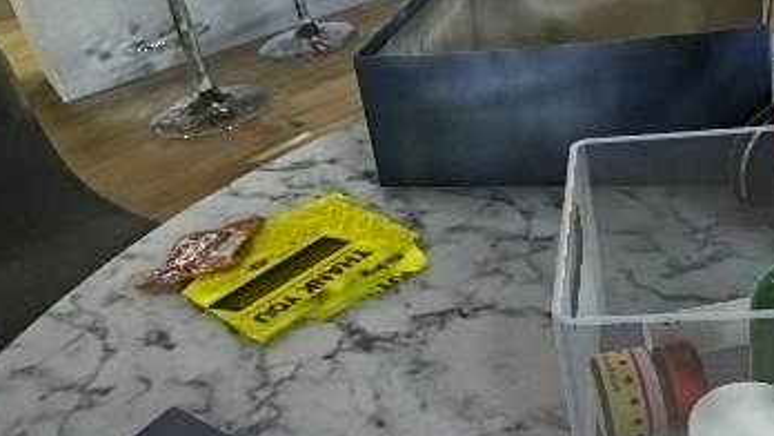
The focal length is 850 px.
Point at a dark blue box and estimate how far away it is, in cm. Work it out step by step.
Pixel: (470, 119)
Endpoints: (358, 87), (773, 43)
Span in pixels = √((773 − 358)² + (87 − 43)²) = 417 px
Real span ≈ 30.8 cm
Distance from the camera = focal length × real span ÷ span in pixels = 850 × 30.8 ÷ 417 = 62.8 cm
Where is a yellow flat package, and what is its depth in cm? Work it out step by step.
Pixel: (332, 263)
Endpoints: (211, 311), (391, 221)
Span in pixels = √((391 − 211)² + (311 − 221)²) = 201 px
Real span ≈ 14.3 cm
Distance from the camera = focal length × real span ÷ span in pixels = 850 × 14.3 ÷ 201 = 60.5 cm
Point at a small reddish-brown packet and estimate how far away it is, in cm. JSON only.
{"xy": [227, 239], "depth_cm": 64.4}
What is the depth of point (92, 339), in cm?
56.8
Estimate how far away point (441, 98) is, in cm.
64.3
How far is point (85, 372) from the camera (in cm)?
53.7
